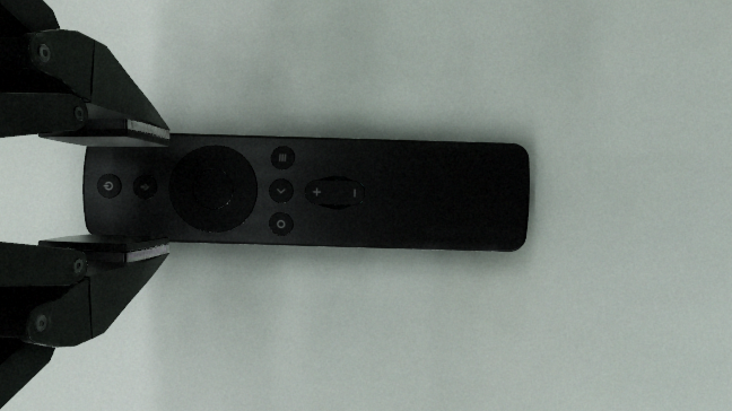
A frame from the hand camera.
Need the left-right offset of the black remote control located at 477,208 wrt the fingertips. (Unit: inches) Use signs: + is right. 4.3
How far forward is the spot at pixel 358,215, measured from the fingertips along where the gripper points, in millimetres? 15
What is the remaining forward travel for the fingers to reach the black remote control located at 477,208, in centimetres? 1.7
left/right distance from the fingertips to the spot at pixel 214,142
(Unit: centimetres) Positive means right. 2.3
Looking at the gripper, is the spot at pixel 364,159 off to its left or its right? right
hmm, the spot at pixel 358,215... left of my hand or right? right
